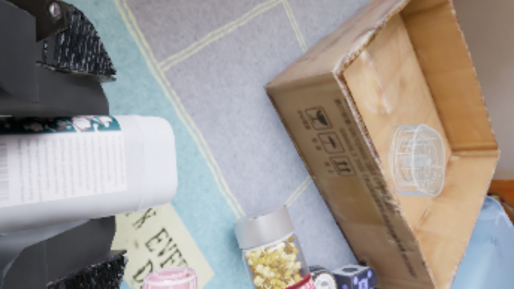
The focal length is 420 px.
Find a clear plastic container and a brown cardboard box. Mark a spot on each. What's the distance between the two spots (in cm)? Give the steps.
Clear plastic container: at (416, 160), depth ≈ 41.7 cm
Brown cardboard box: at (395, 56), depth ≈ 47.8 cm
Difference across the image ≈ 11.5 cm
Depth difference = 47.8 - 41.7 = 6.1 cm
Straight-line distance = √(difference across the image² + depth difference²) = √(11.5² + 6.1²) = 13.0 cm
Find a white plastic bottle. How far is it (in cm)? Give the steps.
Location: (23, 180)
Edges: (27, 117), (32, 228)
Span in pixels = √((32 - 27)² + (228 - 117)²) = 111 px
True span ≈ 3.9 cm
Distance = focal length × true span / span in pixels = 420 × 3.9 / 111 = 14.8 cm
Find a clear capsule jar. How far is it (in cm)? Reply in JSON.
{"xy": [280, 271], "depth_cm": 28.1}
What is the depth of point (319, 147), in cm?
34.8
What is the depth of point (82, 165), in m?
0.15
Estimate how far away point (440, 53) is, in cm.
49.9
